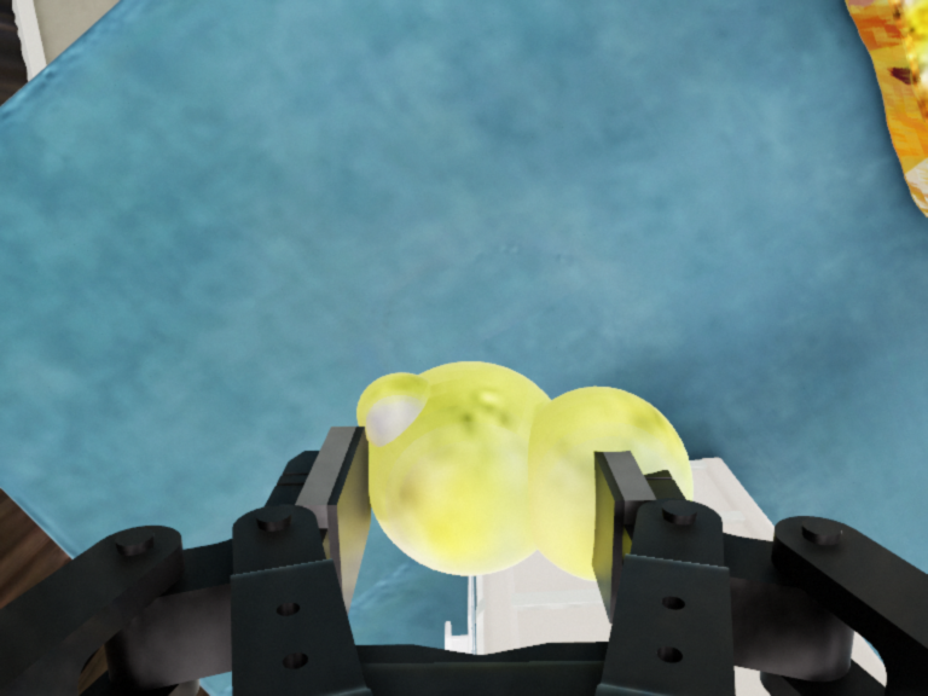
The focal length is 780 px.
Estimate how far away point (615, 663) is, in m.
0.076
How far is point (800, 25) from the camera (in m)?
0.384
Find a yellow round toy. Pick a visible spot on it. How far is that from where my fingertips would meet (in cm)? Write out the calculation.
Where the fingertips would meet: pixel (474, 479), depth ≈ 15.5 cm
Yellow round toy: pixel (464, 494), depth ≈ 14.4 cm
Forward = object depth − fingertip depth = 14.4 − 15.5 = -1.1 cm
Right of the fingertips ≈ -0.2 cm
Down from the fingertips ≈ 0.1 cm
Total distance = √(forward² + right² + down²) = √((-1.1)² + (-0.2)² + 0.1²) = 1.1 cm
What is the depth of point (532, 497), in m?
0.146
